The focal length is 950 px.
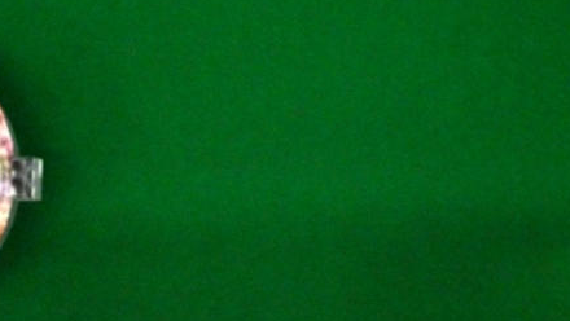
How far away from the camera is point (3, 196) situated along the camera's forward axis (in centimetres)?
12.2

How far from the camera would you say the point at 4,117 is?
0.407ft

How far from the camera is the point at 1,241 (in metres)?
0.127

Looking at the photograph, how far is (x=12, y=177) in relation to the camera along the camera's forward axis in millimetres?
123
